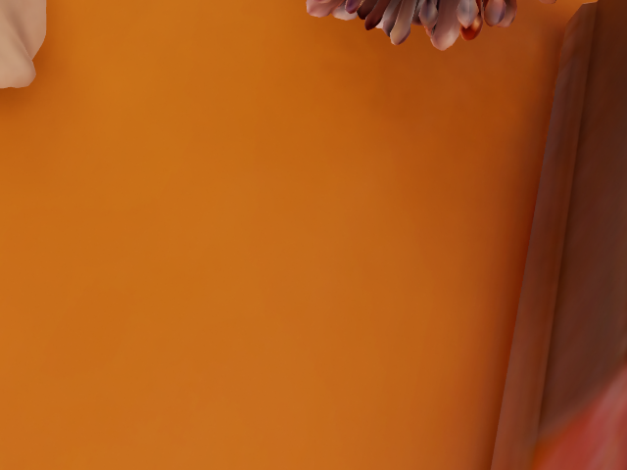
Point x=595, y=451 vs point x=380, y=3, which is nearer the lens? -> point x=595, y=451
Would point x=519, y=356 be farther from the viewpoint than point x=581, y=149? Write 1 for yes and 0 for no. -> 0
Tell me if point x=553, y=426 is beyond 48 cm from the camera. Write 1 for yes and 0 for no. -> 0
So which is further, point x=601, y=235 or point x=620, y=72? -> point x=620, y=72
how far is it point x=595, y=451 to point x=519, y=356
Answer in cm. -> 4.9
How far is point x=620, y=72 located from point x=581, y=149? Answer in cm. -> 2.2
